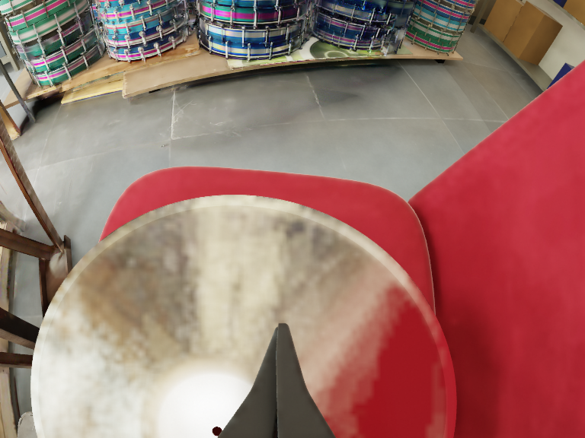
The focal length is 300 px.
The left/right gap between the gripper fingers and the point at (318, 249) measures 2.3 centimeters to the right.
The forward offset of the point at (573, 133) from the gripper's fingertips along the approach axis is 13.4 centimeters.
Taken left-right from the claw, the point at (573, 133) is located 26.7 centimeters to the right.
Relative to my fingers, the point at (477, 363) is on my right.
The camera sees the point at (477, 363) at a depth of 24.7 centimeters.
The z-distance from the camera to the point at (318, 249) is 21.2 centimeters.
